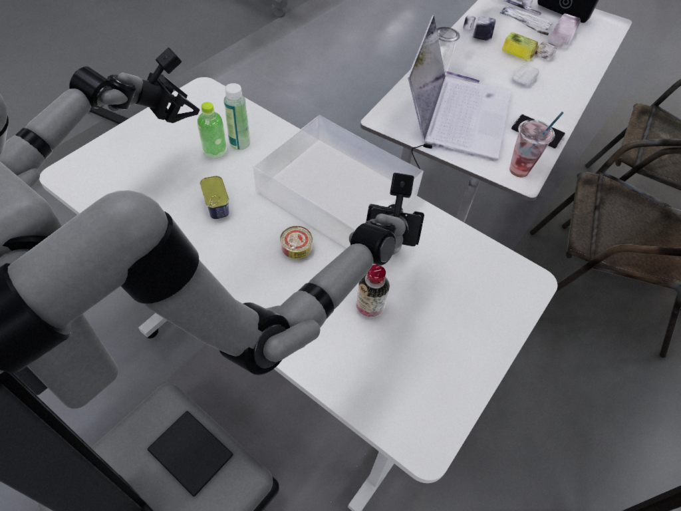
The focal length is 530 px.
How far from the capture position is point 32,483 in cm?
88.6

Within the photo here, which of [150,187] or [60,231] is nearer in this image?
[60,231]

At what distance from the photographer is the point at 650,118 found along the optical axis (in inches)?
87.27

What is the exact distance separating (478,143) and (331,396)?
993mm

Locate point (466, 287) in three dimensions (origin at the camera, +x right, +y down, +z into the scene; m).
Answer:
(0.289, 0.072, 1.205)

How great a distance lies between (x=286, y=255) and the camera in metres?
1.228

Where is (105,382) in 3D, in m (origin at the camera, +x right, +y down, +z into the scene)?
(-0.373, 0.202, 0.833)

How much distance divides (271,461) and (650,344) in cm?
151.2

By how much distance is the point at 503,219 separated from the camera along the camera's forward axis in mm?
2400

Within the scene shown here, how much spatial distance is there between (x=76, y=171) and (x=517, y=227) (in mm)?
1803

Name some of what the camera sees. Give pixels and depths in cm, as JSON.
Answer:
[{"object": "yellow box", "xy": [518, 46], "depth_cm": 194.7}, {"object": "green bottle", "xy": [210, 136], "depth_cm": 134.1}, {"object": "laptop", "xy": [453, 120], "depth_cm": 171.0}, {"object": "chair", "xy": [607, 223], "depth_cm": 186.2}]

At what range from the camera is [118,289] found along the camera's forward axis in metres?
2.061

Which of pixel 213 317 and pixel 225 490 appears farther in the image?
pixel 225 490

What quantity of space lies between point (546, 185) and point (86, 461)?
2.271 meters

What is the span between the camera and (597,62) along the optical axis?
6.526 ft

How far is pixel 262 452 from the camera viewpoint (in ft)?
5.650

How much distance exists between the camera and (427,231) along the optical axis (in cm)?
129.9

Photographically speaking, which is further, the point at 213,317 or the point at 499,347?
the point at 499,347
